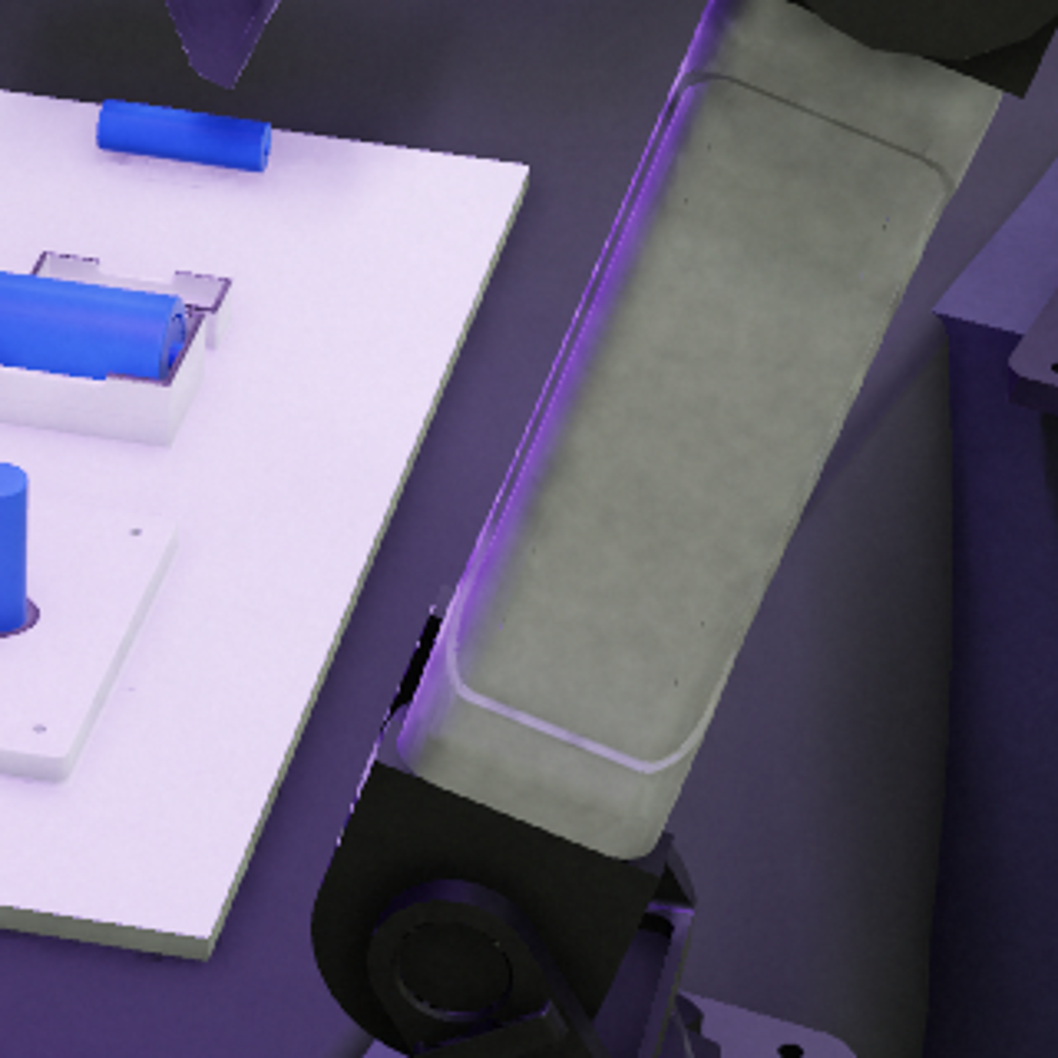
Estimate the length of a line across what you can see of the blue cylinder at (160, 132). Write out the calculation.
Actual size ≈ 5.1 cm
Edge pixels: (96, 124), (270, 148)
Apparent size = √((270 − 96)² + (148 − 124)²) = 176 px
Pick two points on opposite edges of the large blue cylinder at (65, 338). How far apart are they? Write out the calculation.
Actual size ≈ 2.6 cm
Edge pixels: (61, 373), (74, 281)
Apparent size = √((74 − 61)² + (373 − 281)²) = 93 px
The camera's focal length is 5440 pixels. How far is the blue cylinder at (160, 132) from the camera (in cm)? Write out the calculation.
Distance from the camera = focal length × actual size / apparent size = 5440 × 5.1 / 176 = 157.6 cm
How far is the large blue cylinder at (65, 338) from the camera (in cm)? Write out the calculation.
Distance from the camera = focal length × actual size / apparent size = 5440 × 2.6 / 93 = 152.1 cm
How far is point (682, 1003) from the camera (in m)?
1.166
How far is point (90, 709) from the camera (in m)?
1.326
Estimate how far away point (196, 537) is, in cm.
141.0
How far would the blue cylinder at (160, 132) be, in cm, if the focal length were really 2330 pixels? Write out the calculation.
Distance from the camera = focal length × actual size / apparent size = 2330 × 5.1 / 176 = 67.5 cm
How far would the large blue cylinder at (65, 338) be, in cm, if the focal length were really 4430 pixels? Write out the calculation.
Distance from the camera = focal length × actual size / apparent size = 4430 × 2.6 / 93 = 123.8 cm
